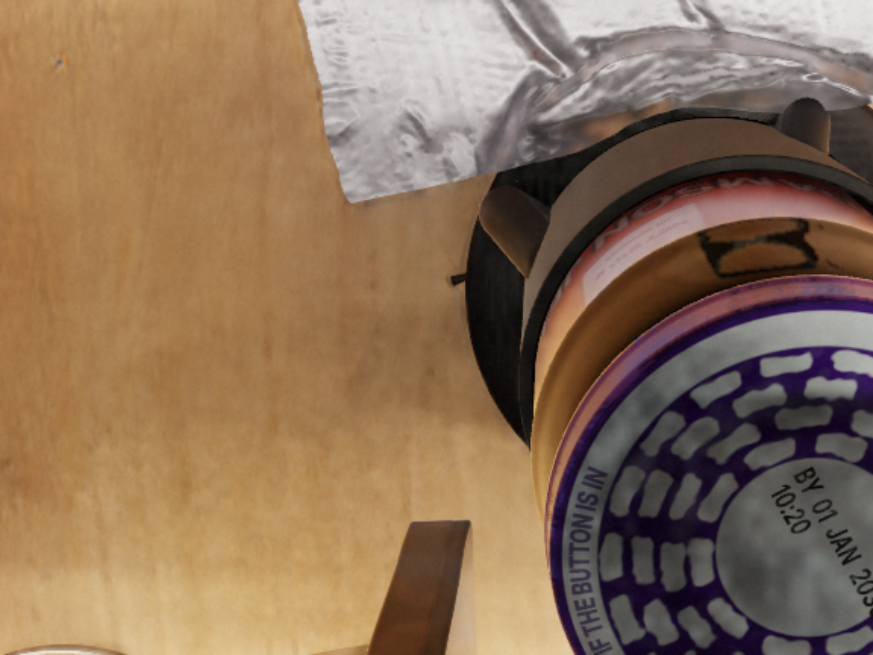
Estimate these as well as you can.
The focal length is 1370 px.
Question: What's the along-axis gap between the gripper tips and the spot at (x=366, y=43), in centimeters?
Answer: Approx. 13.3cm.

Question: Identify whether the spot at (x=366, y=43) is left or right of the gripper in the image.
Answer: Left.

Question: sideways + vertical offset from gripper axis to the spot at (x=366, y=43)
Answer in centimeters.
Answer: Left 7.3cm, then up 5.4cm.

